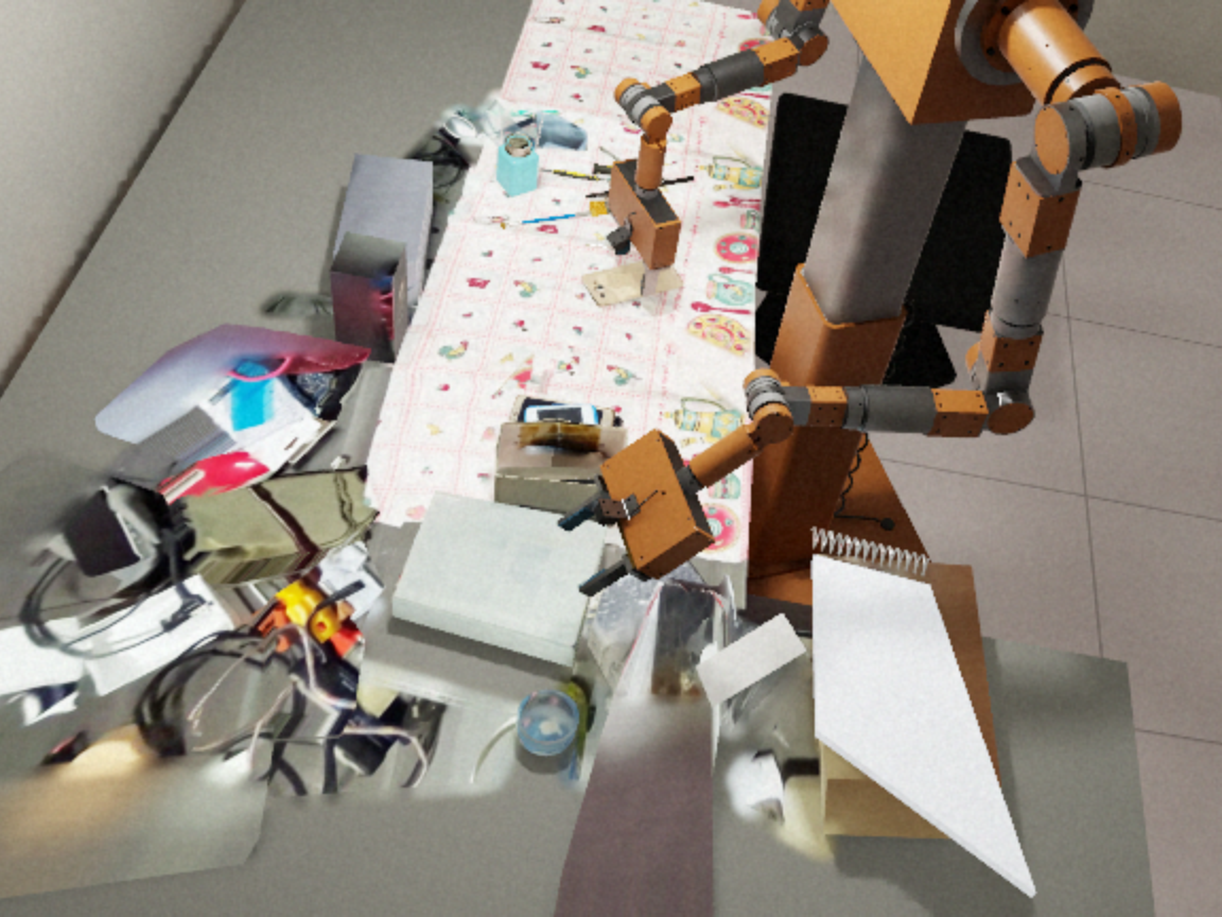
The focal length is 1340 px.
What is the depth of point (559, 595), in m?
1.740
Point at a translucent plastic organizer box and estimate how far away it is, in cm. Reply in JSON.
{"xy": [482, 580], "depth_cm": 173.2}
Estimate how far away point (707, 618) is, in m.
1.757
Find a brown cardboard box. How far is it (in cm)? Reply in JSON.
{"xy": [964, 623], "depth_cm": 177.0}
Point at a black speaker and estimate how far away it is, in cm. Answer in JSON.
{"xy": [363, 319], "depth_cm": 192.7}
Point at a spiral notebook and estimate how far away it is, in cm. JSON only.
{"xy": [887, 648], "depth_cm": 170.2}
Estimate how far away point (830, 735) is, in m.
1.607
